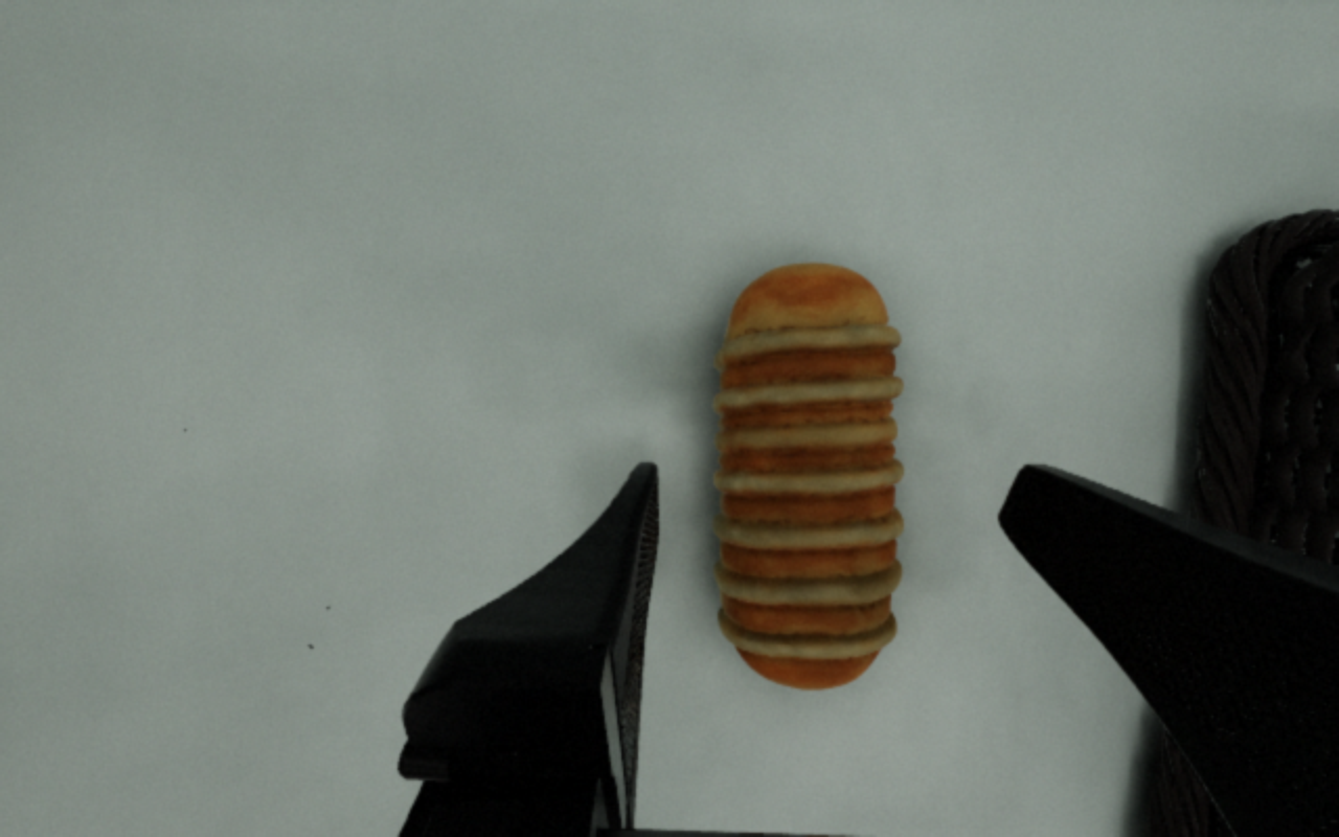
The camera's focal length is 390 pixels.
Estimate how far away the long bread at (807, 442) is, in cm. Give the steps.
True span: about 13.9 cm
Opposite edges: (807, 263), (807, 690)
Span in the image = 690 - 263 = 427 px
Distance from the camera = focal length * true span / span in the image = 390 * 13.9 / 427 = 12.7 cm
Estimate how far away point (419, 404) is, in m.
0.165
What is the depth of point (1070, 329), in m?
0.155
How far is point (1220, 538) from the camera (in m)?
0.073
